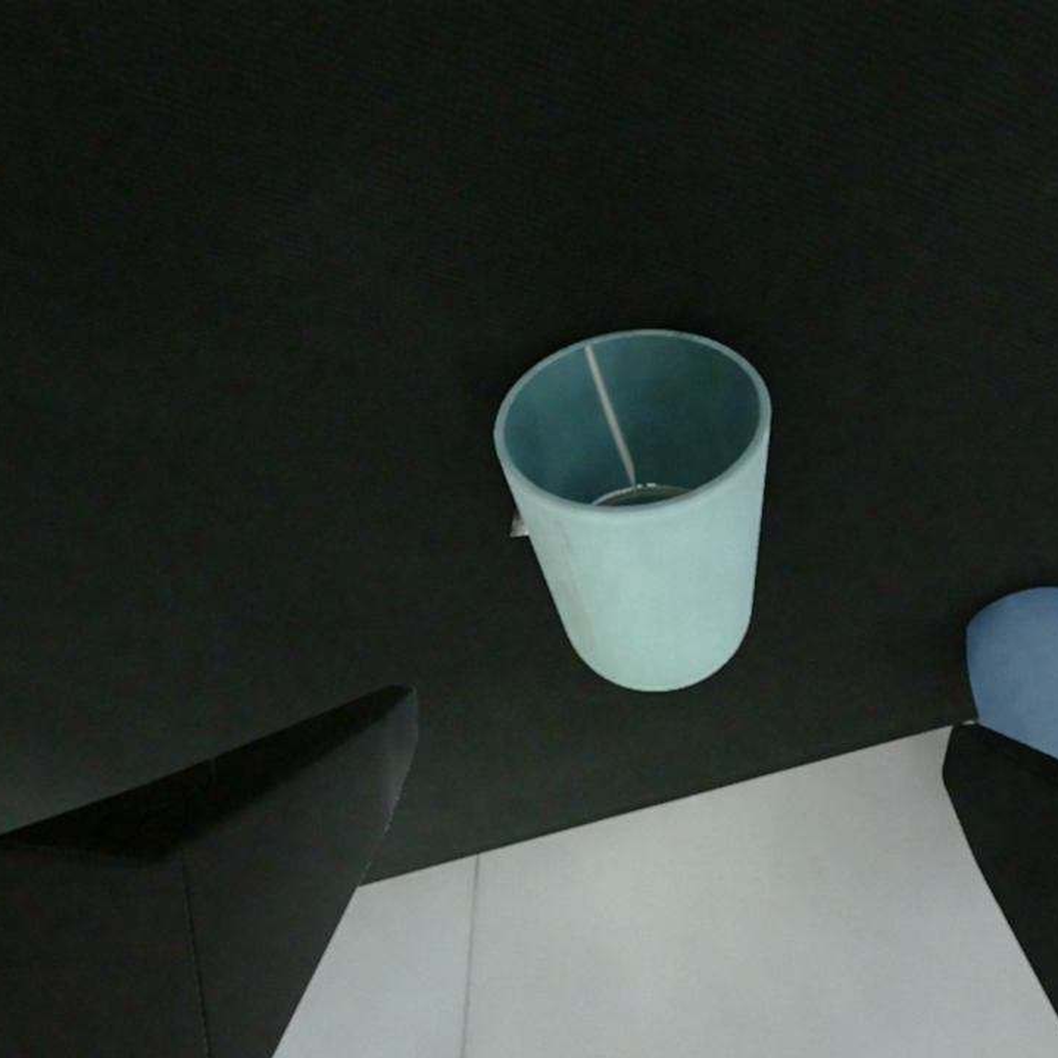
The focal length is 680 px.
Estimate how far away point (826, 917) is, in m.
0.404
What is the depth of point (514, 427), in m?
0.187
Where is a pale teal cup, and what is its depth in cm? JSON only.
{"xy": [677, 420], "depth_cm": 21.7}
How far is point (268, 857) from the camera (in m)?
0.071
